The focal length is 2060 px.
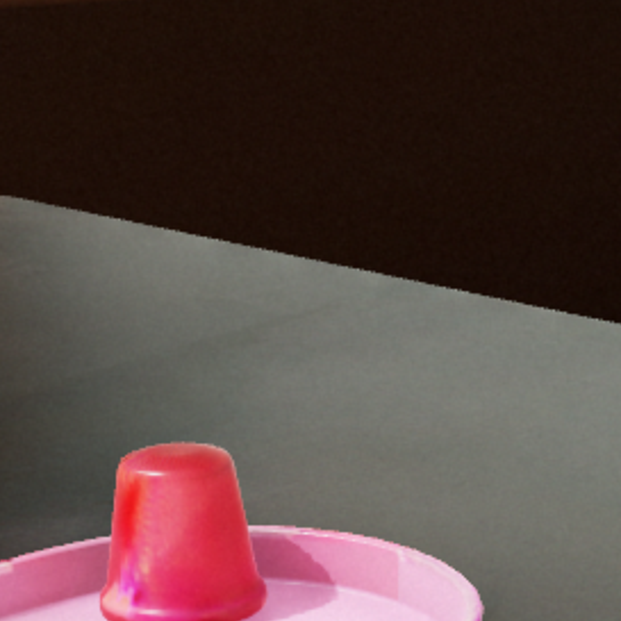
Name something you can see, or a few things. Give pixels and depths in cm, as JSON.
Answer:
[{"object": "red thimble", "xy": [171, 537], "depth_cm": 24.3}]

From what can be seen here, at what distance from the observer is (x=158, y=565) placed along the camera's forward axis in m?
0.24

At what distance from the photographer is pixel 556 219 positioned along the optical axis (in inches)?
42.34

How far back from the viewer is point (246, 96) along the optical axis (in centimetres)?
95.2

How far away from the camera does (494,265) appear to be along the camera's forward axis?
41.53 inches

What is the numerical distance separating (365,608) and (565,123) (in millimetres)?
838

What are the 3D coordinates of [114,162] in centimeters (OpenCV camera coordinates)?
(-8.7, -6.5, 91.6)

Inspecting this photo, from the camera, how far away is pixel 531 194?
3.487 feet

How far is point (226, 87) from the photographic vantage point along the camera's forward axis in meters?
0.94

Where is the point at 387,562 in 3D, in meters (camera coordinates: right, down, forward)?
(0.010, 0.031, 0.253)

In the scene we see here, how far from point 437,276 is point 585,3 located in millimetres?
165

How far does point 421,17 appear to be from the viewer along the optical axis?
100.6 centimetres

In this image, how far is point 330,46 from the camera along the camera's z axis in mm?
976

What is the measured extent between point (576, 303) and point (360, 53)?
0.20 meters
